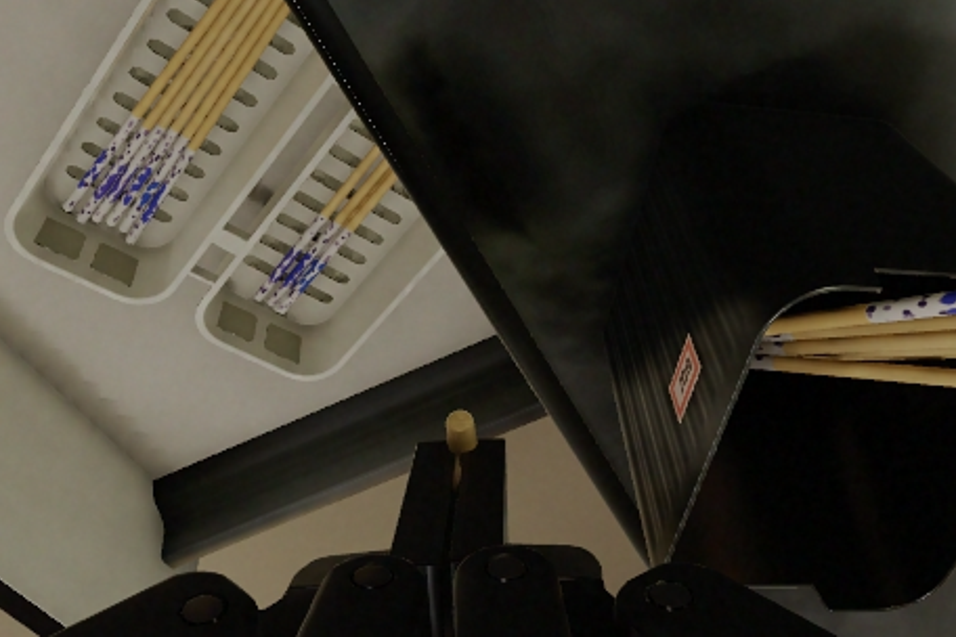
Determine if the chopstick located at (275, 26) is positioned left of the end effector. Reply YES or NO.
YES.

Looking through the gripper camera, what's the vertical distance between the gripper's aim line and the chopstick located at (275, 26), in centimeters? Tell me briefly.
7.1cm up relative to the gripper axis.

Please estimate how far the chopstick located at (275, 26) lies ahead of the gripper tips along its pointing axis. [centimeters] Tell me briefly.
38.6cm in the pointing direction.

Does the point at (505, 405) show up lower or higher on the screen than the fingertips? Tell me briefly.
The point at (505, 405) is higher in the frame.

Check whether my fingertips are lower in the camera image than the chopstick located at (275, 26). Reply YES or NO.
YES.

